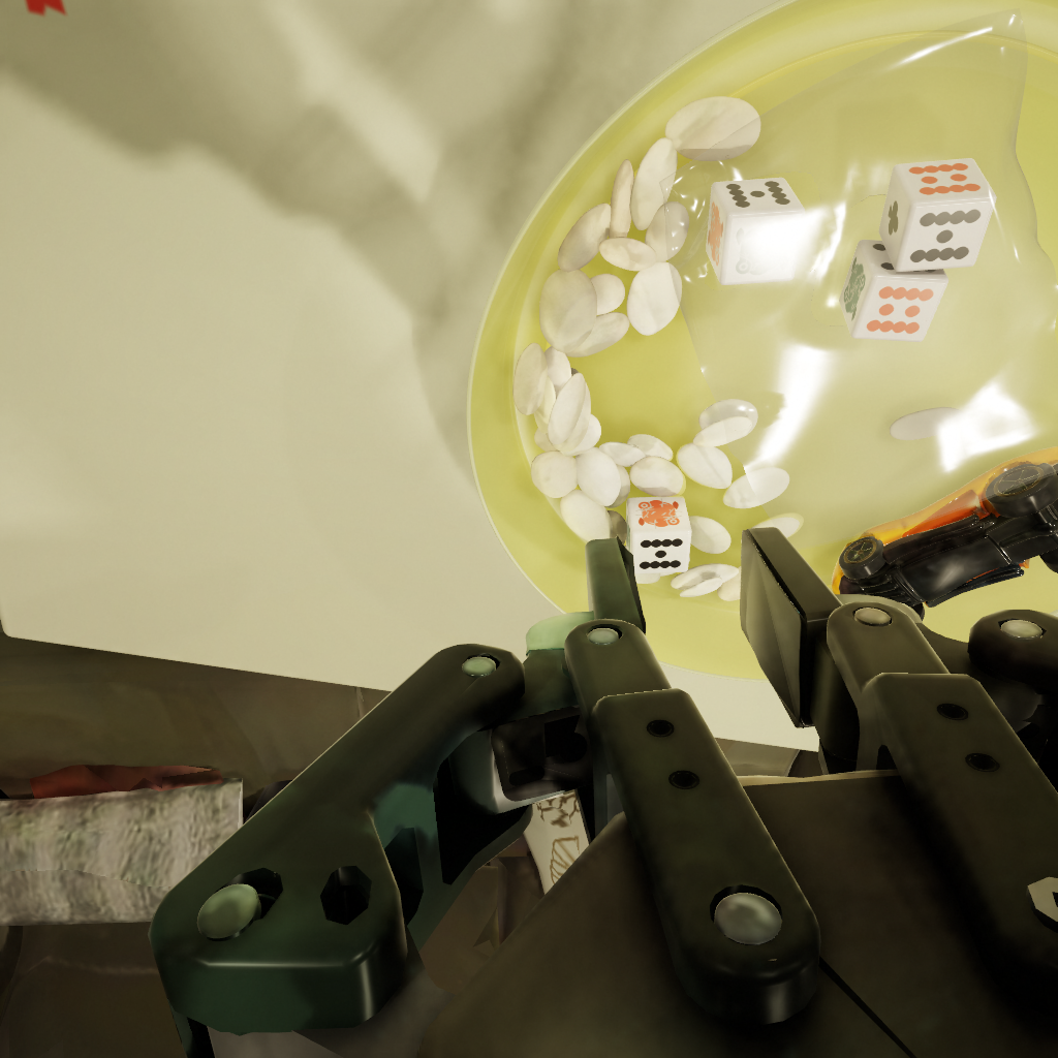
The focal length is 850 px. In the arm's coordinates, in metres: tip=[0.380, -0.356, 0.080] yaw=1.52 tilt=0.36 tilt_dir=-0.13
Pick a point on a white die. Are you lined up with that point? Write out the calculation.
White die: pixel (653, 541)
Going straight down, the gripper lands at: (647, 409)
Gap right in the image: about 0.002 m
Gap up in the image: about -0.033 m
Image right, in the arm's axes = (cos(yaw), sin(yaw)) = (cos(1.52), sin(1.52)) = (0.051, 0.999)
Image up, in the arm's axes = (-sin(yaw), cos(yaw)) = (-0.999, 0.051)
Move = gap right * image right + gap up * image up = 0.002 * (0.051, 0.999) + (-0.033) * (-0.999, 0.051) = (0.033, 0.000) m
Target = tip + move = (0.380, -0.356) + (0.033, 0.000) = (0.413, -0.356) m
Length of the move = sqrt(0.033^2 + 0.000^2) = 0.033 m
Lined up (within 0.02 m)? 0.033 >= 0.02, so no
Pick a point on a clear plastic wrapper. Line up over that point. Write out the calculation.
Clear plastic wrapper: pixel (863, 256)
Going straight down, the gripper lands at: (647, 409)
Gap right in the image: about 0.039 m
Gap up in the image: about 0.046 m
Image right, in the arm's axes = (cos(yaw), sin(yaw)) = (cos(1.52), sin(1.52)) = (0.051, 0.999)
Image up, in the arm's axes = (-sin(yaw), cos(yaw)) = (-0.999, 0.051)
Move = gap right * image right + gap up * image up = 0.039 * (0.051, 0.999) + 0.046 * (-0.999, 0.051) = (-0.044, 0.041) m
Target = tip + move = (0.380, -0.356) + (-0.044, 0.041) = (0.336, -0.315) m
Length of the move = sqrt((-0.044)^2 + 0.041^2) = 0.060 m
Lined up before the move (within 0.02 m)? 0.060 >= 0.02, so no
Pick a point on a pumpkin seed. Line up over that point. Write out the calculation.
Pumpkin seed: pixel (586, 230)
Going straight down, the gripper lands at: (647, 409)
Gap right in the image: about -0.016 m
Gap up in the image: about 0.047 m
Image right, in the arm's axes = (cos(yaw), sin(yaw)) = (cos(1.52), sin(1.52)) = (0.051, 0.999)
Image up, in the arm's axes = (-sin(yaw), cos(yaw)) = (-0.999, 0.051)
Move = gap right * image right + gap up * image up = -0.016 * (0.051, 0.999) + 0.047 * (-0.999, 0.051) = (-0.048, -0.014) m
Target = tip + move = (0.380, -0.356) + (-0.048, -0.014) = (0.332, -0.370) m
Length of the move = sqrt((-0.048)^2 + (-0.014)^2) = 0.050 m
Lined up before the move (within 0.02 m)? 0.050 >= 0.02, so no
